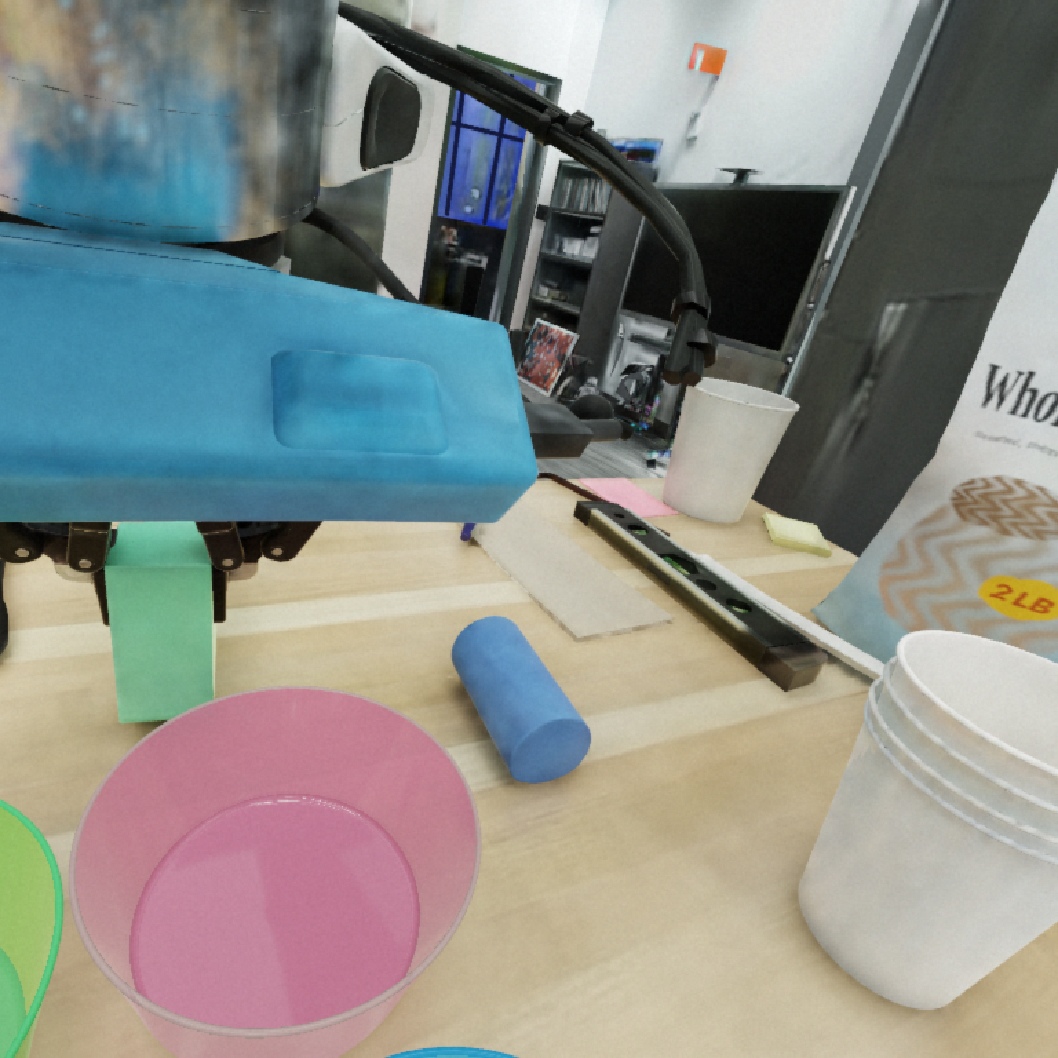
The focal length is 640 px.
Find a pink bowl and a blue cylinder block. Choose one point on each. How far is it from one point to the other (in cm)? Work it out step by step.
Pink bowl: pixel (306, 824), depth ≈ 24.9 cm
Blue cylinder block: pixel (550, 748), depth ≈ 28.0 cm
Offset across the image ≈ 10.1 cm
Depth offset = 28.0 − 24.9 = 3.1 cm
Distance = √(offset across the image² + depth offset²) = √(10.1² + 3.1²) = 10.6 cm
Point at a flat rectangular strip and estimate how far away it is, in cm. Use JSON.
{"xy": [557, 577], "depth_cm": 46.2}
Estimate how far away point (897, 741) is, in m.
0.205
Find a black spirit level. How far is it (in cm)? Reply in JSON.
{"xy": [751, 633], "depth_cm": 40.7}
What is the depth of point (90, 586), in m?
0.367
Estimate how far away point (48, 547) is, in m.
0.226
